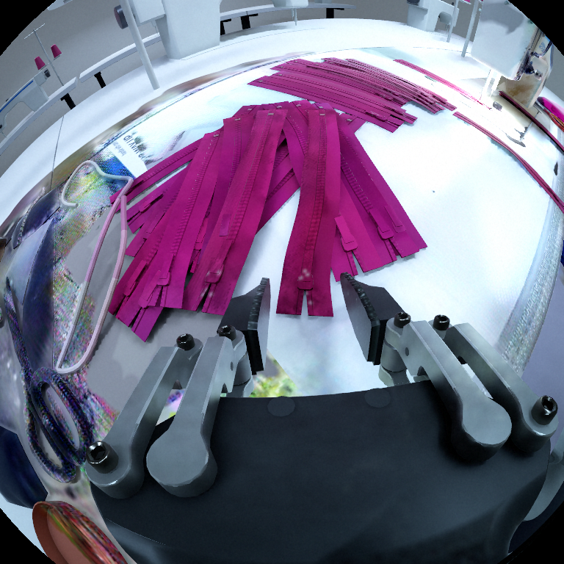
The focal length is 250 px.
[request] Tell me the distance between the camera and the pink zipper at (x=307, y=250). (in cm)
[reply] 15.9
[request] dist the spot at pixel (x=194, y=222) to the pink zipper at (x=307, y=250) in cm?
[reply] 8.1
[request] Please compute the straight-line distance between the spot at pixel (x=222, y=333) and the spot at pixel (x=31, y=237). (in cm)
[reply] 34.1
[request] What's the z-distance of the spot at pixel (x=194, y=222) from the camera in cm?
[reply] 16.5
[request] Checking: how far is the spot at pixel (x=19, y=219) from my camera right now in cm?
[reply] 23.2
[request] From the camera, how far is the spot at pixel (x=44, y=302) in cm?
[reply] 16.1
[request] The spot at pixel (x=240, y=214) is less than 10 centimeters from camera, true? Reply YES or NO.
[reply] NO.
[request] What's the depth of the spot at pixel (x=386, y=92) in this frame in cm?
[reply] 25.3
